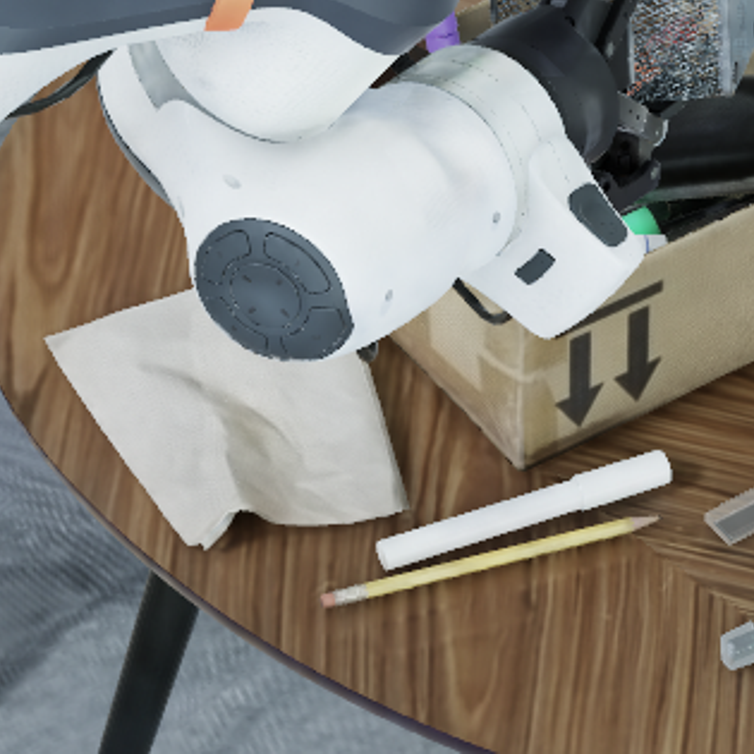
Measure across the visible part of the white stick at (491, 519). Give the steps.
Physical size: about 14.7 cm
Opposite edges: (378, 555), (669, 464)
Size in pixels = sqrt((669 - 378)^2 + (555 - 464)^2) = 305 px
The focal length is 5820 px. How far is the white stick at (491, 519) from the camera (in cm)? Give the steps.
Distance from the camera = focal length * physical size / size in pixels = 5820 * 14.7 / 305 = 280.5 cm
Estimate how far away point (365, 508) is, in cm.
275.1
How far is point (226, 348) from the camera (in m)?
2.819
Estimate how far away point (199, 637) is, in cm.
332.8
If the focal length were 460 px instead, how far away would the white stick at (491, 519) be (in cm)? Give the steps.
Distance from the camera = focal length * physical size / size in pixels = 460 * 14.7 / 305 = 22.2 cm
